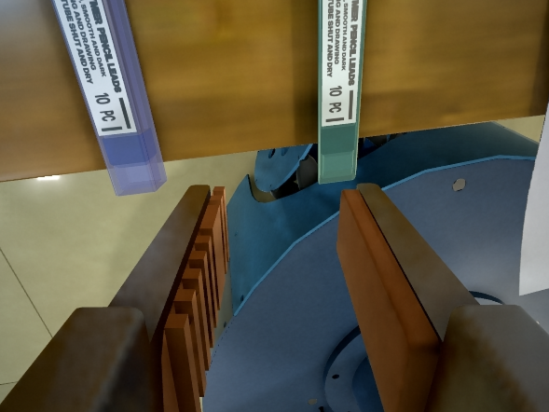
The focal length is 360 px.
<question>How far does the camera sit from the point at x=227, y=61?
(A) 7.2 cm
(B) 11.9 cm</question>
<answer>A</answer>
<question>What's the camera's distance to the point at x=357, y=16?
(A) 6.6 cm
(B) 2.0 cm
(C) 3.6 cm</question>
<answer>A</answer>
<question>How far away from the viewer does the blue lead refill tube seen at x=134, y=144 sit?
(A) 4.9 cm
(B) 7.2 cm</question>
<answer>B</answer>
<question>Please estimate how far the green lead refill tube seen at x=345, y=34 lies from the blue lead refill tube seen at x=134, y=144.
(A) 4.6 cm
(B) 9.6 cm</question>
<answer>A</answer>
